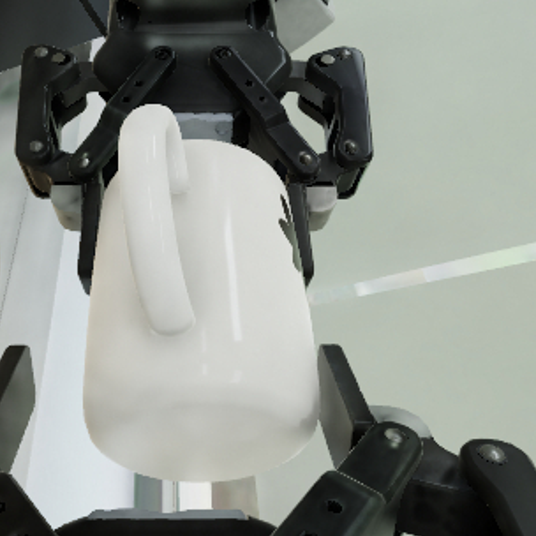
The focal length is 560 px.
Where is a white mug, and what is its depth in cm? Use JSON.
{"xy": [231, 321], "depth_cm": 14.0}
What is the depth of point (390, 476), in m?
0.11
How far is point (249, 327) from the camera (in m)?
0.14
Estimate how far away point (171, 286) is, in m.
0.13
